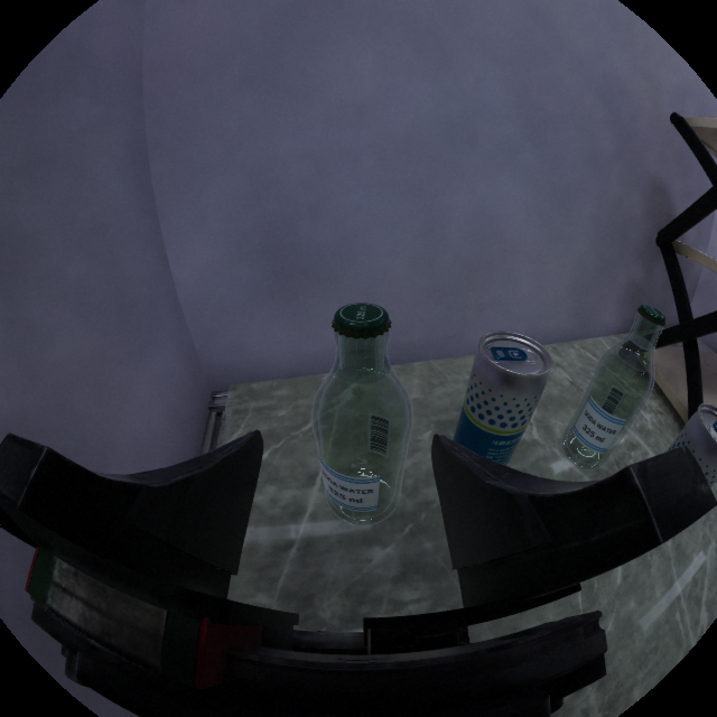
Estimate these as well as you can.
- Approach-axis distance from fingertips to the silver blue can at (505, 355), please. Report lengths in mm. Reply in plain English.
- That'd be 56 mm.
- fingertips to the spot at pixel (217, 242), forward component along the approach axis only? Report lengths in mm. Reply in plain English.
- 199 mm forward.
- Is the spot at pixel (217, 242) rightward of where the gripper currently is? (Y/N)
- N
- How far are the pincers' tips from the spot at pixel (91, 195)? Report lengths in mm. Reply in plain English.
- Close to 230 mm.
- Straight-line distance, gripper fingertips to the spot at pixel (81, 361)? Report lengths in mm. Reply in plain English.
- Close to 165 mm.
